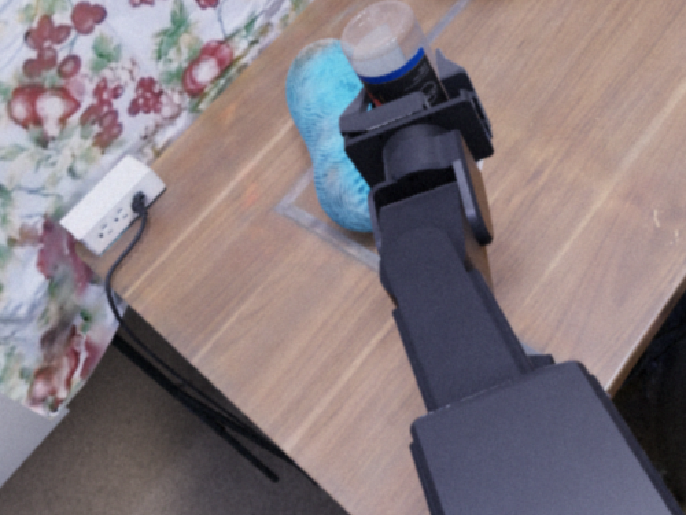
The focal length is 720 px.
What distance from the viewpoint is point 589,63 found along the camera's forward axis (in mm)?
876

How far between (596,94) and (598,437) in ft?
2.13

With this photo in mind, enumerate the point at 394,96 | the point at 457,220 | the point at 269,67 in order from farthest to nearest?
the point at 269,67 → the point at 394,96 → the point at 457,220

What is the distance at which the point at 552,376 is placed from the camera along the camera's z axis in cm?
31.4

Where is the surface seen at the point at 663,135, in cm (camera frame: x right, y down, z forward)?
(34.6, -13.4, 78.1)

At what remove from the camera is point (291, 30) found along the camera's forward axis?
115.6 cm

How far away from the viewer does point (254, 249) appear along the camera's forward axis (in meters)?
0.92

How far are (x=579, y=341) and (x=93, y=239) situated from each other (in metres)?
0.66

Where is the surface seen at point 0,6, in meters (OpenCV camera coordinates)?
(-0.421, -0.310, 0.857)

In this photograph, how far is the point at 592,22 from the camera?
913 millimetres

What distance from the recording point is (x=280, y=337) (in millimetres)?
826

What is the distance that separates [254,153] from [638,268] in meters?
0.54

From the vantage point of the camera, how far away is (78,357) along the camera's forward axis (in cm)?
115.4

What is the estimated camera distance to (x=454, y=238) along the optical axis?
1.469 ft

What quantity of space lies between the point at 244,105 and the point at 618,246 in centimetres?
60.2

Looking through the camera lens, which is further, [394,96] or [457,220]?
[394,96]
